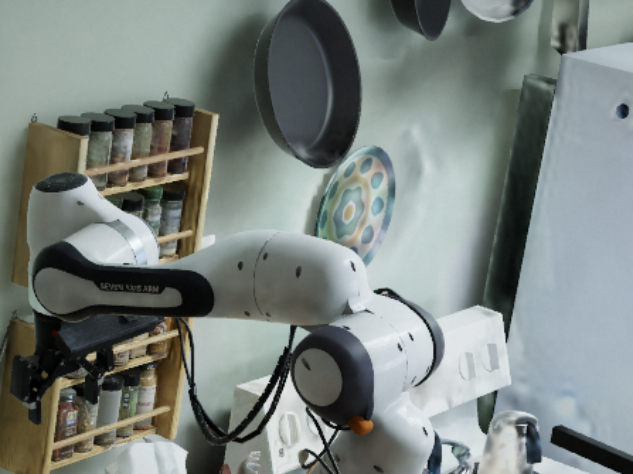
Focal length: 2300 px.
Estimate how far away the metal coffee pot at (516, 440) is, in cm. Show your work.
True size ≈ 10.6 cm
Edges: (484, 444), (542, 459)
Size in the image = sqrt((542 - 484)^2 + (459 - 444)^2) = 60 px
Distance from the camera = focal length * true size / size in the image = 2300 * 10.6 / 60 = 406.3 cm
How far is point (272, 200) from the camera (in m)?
3.820
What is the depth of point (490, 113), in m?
4.343
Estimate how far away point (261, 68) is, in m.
3.490
